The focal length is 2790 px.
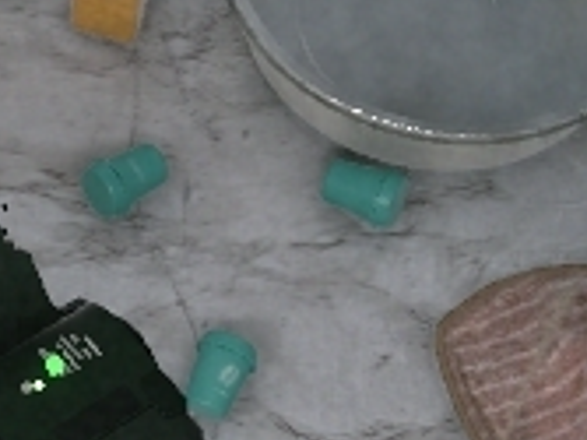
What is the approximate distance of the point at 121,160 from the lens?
1572mm

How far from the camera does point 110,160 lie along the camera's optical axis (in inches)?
61.90

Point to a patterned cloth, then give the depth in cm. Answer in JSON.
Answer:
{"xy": [539, 360], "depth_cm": 156.2}

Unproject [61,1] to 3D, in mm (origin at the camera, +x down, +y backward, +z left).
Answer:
(-129, -1656, 137)

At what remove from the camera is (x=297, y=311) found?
5.151ft

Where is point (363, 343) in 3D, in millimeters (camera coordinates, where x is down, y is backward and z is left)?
(69, -1564, -39)

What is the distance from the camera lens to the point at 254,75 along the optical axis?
1.644 meters

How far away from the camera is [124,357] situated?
1.056 meters

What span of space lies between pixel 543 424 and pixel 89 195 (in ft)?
0.932

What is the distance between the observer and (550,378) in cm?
155.6

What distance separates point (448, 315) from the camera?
5.157 ft

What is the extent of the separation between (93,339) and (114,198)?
504 millimetres

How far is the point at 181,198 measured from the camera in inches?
62.92
